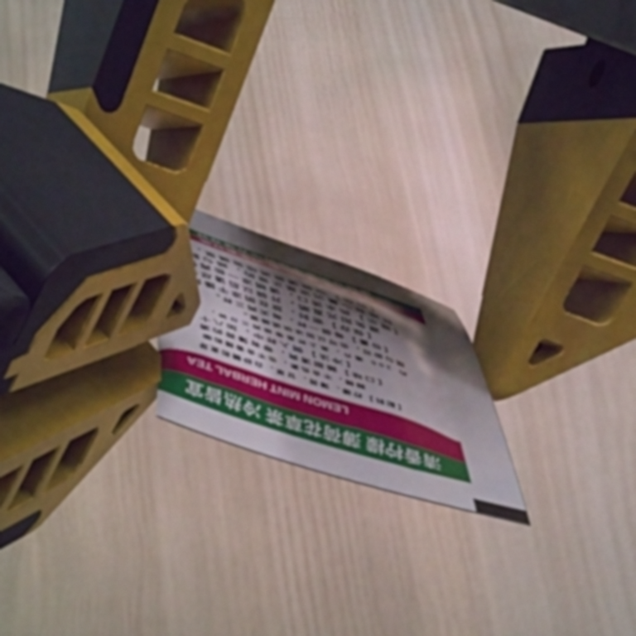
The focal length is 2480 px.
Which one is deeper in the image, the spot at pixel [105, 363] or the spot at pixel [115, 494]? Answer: the spot at pixel [115, 494]
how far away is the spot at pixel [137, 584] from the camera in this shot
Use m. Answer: approx. 0.631 m
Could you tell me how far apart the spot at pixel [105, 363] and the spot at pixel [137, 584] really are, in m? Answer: approx. 0.218 m
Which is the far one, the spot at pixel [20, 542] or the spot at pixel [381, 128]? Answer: the spot at pixel [381, 128]
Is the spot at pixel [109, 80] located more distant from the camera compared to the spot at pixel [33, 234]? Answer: yes
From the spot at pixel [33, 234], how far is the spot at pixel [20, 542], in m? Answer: approx. 0.292 m
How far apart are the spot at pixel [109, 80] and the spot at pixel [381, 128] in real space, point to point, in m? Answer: approx. 0.326 m
